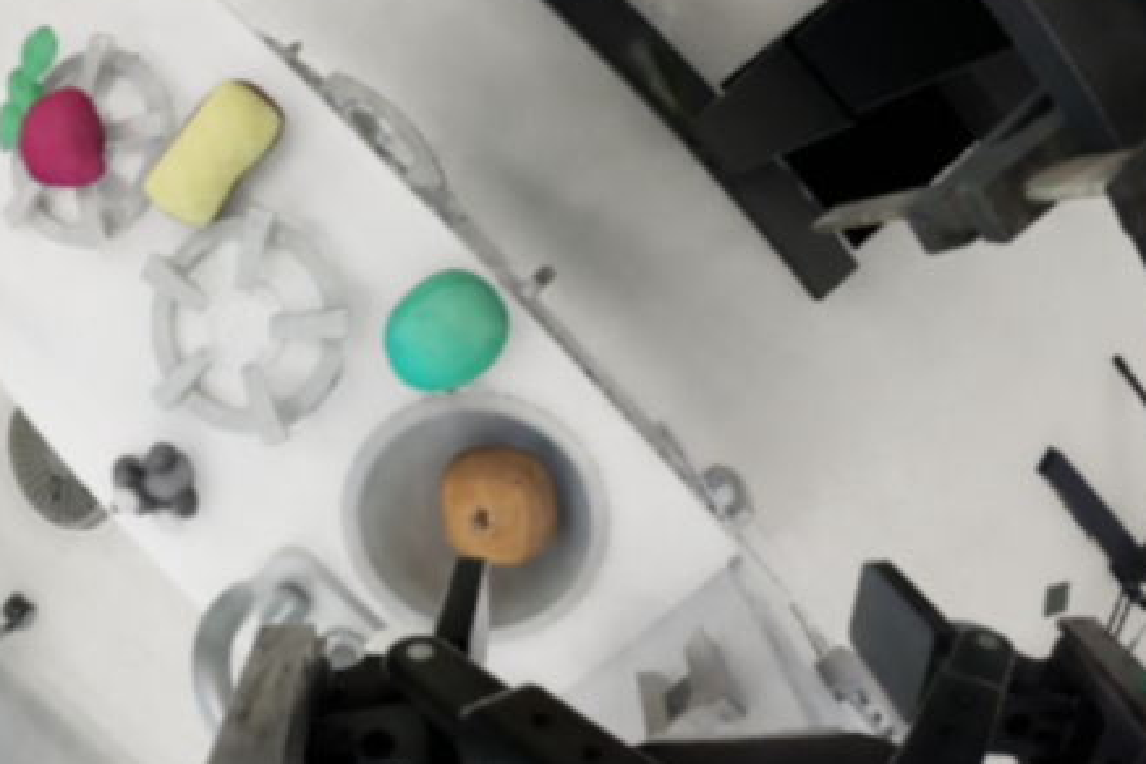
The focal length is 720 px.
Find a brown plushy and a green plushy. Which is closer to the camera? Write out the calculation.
Brown plushy: at (485, 519), depth: about 43.8 cm
Green plushy: at (427, 344), depth: about 34.4 cm
Depths: 34.4 < 43.8
Answer: green plushy
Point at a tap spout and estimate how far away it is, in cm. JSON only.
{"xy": [213, 692], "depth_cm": 28.9}
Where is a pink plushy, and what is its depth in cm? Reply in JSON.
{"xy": [69, 126], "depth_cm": 30.7}
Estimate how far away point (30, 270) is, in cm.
38.6
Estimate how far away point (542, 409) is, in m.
0.415
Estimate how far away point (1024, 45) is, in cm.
14.1
